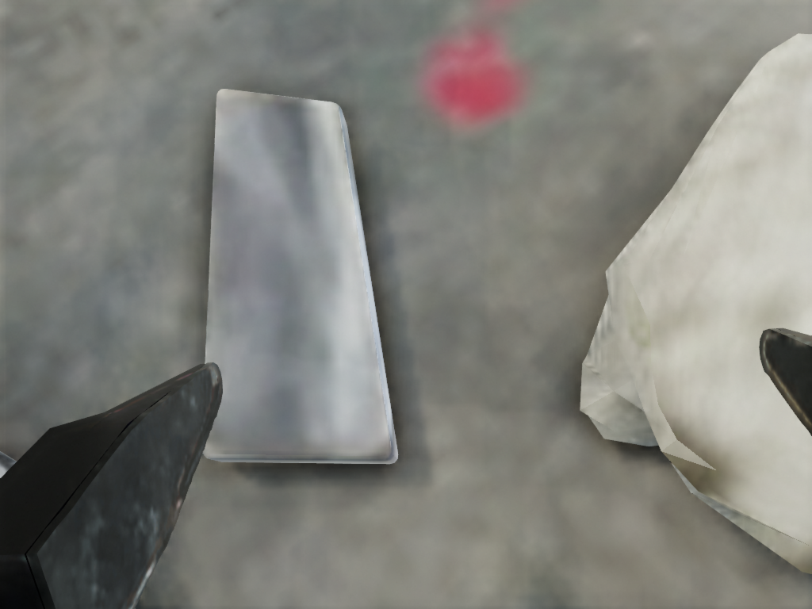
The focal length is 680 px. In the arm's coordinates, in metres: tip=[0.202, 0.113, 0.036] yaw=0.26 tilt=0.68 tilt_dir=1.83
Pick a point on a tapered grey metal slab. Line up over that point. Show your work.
Tapered grey metal slab: at (289, 166)
Going straight down, the gripper lands at: (472, 408)
Offset right in the image ≈ -0.056 m
Offset up in the image ≈ 0.083 m
Image right, in the arm's axes = (cos(yaw), sin(yaw)) = (cos(0.26), sin(0.26)) = (0.966, 0.257)
Image up, in the arm's axes = (-sin(yaw), cos(yaw)) = (-0.257, 0.966)
Move = offset right × image right + offset up × image up = -0.056 × (0.966, 0.257) + 0.083 × (-0.257, 0.966) = (-0.075, 0.066) m
New position = tip + move = (0.202, 0.113) + (-0.075, 0.066) = (0.127, 0.179) m
Length of the move = √((-0.075)² + 0.066²) = 0.100 m
Already lined up (within 0.02 m)? 0.100 ≥ 0.02, so no
